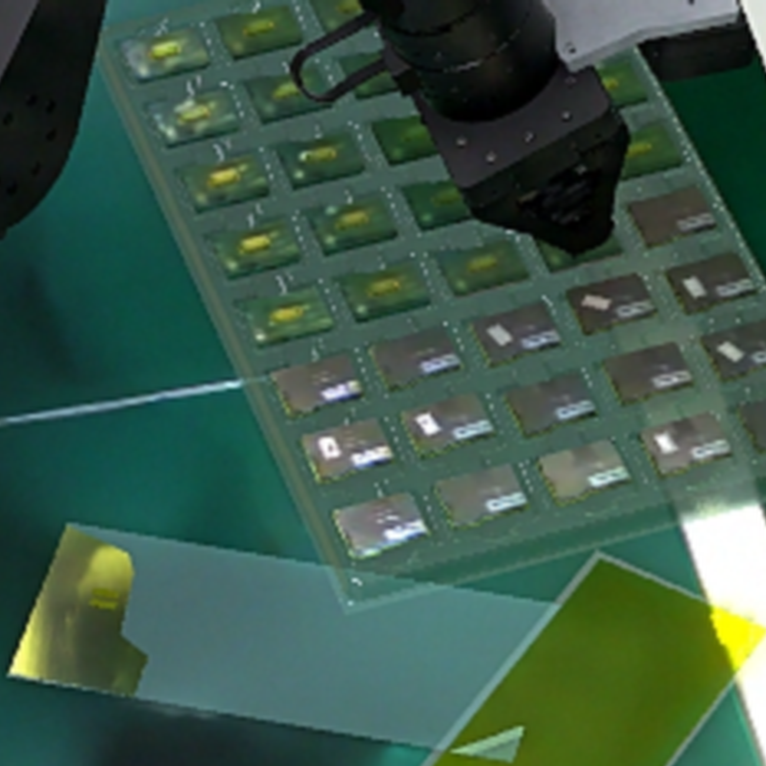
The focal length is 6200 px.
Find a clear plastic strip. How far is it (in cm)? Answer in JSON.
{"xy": [432, 688], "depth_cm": 226.8}
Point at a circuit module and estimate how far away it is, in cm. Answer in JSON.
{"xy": [484, 274], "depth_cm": 240.6}
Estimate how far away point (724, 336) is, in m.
2.382
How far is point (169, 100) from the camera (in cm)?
247.3
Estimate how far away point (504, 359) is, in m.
2.374
